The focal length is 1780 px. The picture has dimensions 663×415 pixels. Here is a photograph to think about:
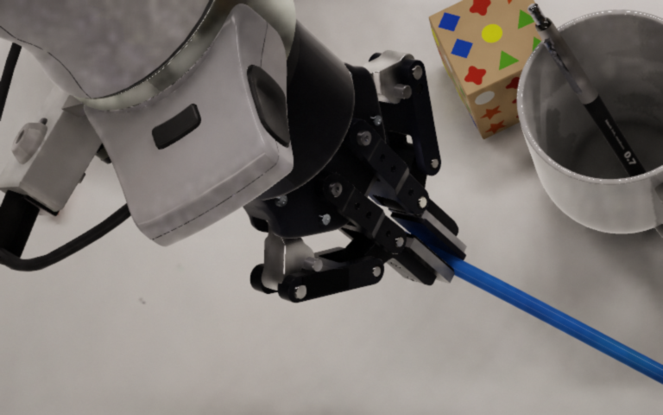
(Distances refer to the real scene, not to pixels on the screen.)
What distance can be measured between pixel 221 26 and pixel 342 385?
1.002 feet

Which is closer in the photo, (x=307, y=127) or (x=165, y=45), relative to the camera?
(x=165, y=45)

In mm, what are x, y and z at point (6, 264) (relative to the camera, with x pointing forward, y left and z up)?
(754, 138, -24)

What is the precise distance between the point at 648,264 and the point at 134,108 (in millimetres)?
341

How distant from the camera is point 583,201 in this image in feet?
2.83

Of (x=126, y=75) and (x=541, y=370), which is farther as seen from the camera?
(x=541, y=370)

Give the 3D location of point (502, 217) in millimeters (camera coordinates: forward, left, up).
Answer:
(943, -91, -5)

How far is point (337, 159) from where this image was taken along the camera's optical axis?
0.77 meters

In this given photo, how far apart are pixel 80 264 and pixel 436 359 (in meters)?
0.21

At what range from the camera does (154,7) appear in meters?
0.66

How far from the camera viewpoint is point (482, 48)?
0.92 m

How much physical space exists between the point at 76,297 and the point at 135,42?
1.141 feet

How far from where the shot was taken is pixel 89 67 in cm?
66.6

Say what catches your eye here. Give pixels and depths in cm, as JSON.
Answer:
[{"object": "blue cylinder", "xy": [476, 274], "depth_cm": 83.7}]

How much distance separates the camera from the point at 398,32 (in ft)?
3.28

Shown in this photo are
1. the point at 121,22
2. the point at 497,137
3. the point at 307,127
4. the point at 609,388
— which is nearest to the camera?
the point at 121,22

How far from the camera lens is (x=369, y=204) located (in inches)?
30.83

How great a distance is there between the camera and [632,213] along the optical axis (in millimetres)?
866
